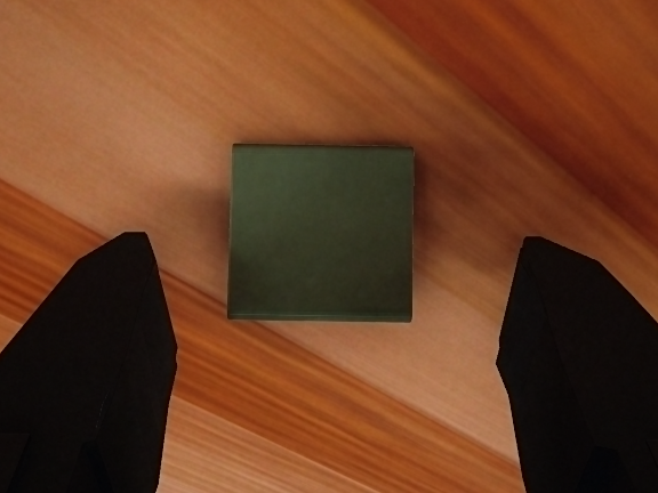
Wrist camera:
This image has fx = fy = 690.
The green wooden roof block at (320, 211) and the surface at (627, 62): distance? Reply in plain English.
Answer:
roughly 0.051 m
distance from camera to the green wooden roof block at (320, 211)? Reply in plain English.
Answer:
Maybe 0.108 m.
In terms of distance to the camera, which is greater: the surface at (407, 61) or the surface at (179, 360)? Reply in plain English.
Answer:
The surface at (179, 360) sits farther back.
At what distance from the camera does the surface at (375, 82) appear? Reply in plain English.
Answer:
Around 0.104 m.
If you stretched a string from the surface at (179, 360) straight to the surface at (407, 61), how long would it be? Reply in plain English.
Answer:
Around 0.079 m, point to point.
